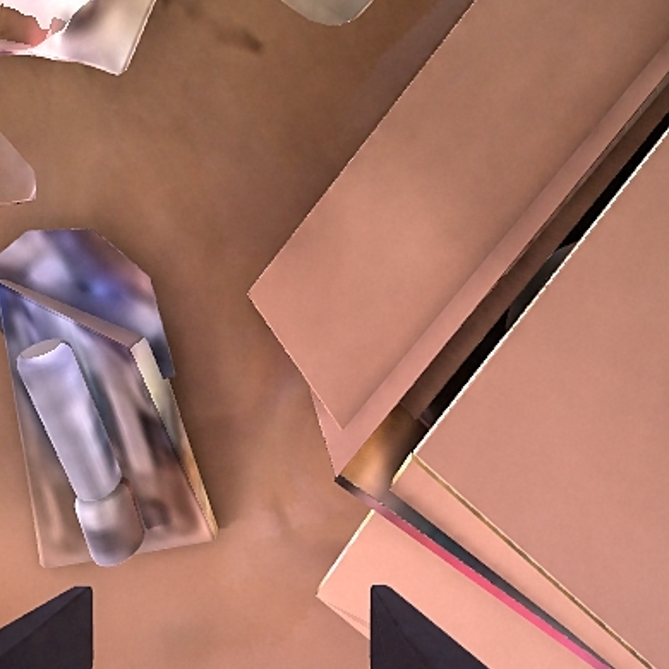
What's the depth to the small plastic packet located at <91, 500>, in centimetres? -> 18.7 centimetres
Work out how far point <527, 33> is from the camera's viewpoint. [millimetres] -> 152 millimetres
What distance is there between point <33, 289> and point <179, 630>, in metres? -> 0.212 metres
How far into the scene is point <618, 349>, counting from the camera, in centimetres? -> 14.8 centimetres
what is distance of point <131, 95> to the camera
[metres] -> 0.176 metres
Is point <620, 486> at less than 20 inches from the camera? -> yes
